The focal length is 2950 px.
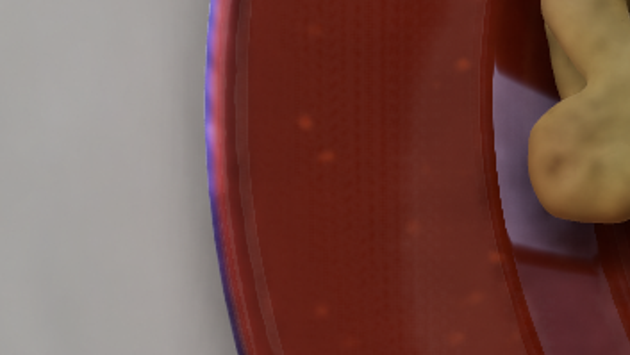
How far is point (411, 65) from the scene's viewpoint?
0.373 meters

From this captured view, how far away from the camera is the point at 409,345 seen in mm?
361

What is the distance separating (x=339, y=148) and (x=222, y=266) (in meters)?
0.021

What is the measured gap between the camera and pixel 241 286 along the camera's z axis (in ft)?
1.185

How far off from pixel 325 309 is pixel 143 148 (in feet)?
0.147

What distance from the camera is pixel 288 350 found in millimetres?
359

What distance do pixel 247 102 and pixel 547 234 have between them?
0.041 metres

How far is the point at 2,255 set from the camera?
15.44 inches

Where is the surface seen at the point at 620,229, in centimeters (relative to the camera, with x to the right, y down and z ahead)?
(3.9, 0.7, 37.7)

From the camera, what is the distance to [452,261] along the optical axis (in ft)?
1.197

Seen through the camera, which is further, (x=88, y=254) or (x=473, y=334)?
(x=88, y=254)

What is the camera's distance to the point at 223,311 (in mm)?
385

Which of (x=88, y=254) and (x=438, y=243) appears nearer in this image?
(x=438, y=243)

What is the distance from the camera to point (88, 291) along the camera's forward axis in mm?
389

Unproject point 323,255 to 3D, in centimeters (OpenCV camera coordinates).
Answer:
(0.1, 1.0, 36.4)

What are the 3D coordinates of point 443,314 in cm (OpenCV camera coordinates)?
(1.6, 1.7, 36.2)

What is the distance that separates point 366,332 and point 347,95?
0.031 meters

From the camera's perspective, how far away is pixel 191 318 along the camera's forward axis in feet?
1.264

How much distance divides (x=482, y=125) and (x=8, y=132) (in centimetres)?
6.8

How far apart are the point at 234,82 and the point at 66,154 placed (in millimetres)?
35
